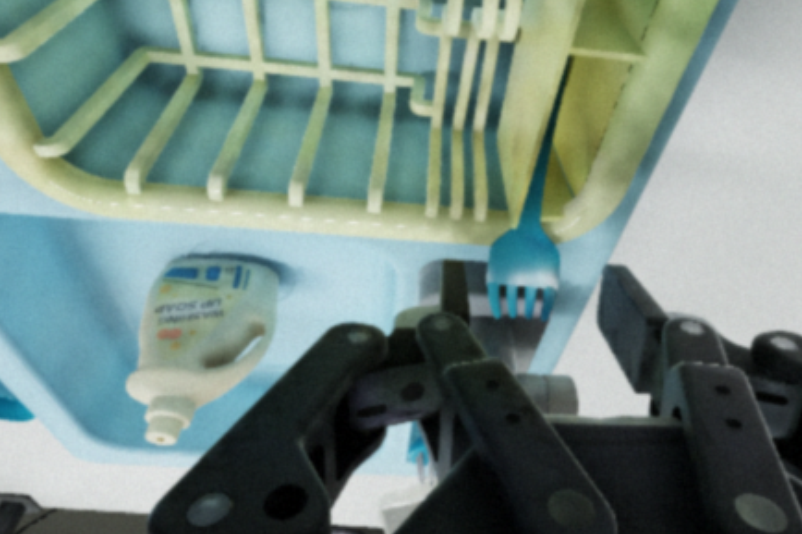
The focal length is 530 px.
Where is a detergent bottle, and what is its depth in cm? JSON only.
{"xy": [189, 296], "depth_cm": 26.1}
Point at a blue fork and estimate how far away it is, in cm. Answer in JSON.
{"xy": [510, 261], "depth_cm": 17.5}
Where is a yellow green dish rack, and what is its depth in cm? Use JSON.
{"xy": [603, 26], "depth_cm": 14.3}
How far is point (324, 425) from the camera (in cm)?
9.6
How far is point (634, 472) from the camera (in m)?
0.083
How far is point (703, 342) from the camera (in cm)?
11.7
